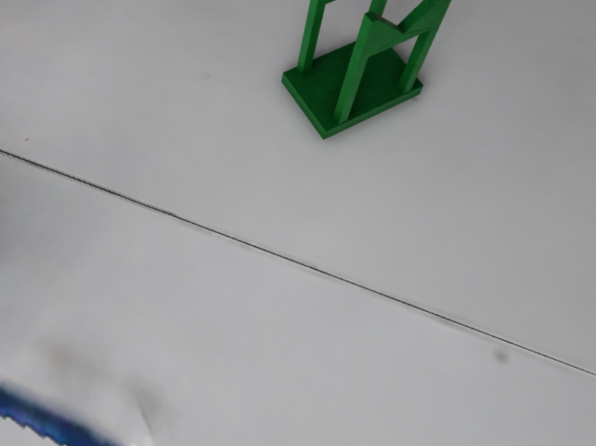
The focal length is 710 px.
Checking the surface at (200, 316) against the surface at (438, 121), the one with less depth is the surface at (200, 316).
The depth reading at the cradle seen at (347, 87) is 494mm.
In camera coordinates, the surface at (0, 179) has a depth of 491mm.
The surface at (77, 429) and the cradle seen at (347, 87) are 285mm apart.
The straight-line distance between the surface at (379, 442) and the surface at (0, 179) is 312mm.
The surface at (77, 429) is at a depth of 429mm.
